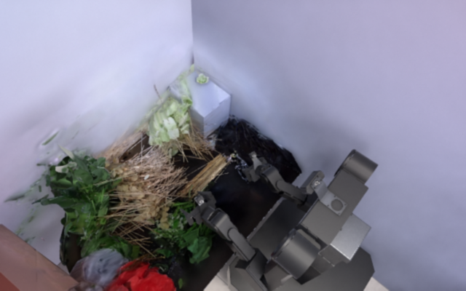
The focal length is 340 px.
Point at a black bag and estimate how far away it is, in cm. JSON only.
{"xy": [226, 130], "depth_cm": 181.8}
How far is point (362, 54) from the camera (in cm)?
106.0
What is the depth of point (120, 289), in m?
1.37
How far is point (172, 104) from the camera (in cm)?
168.0
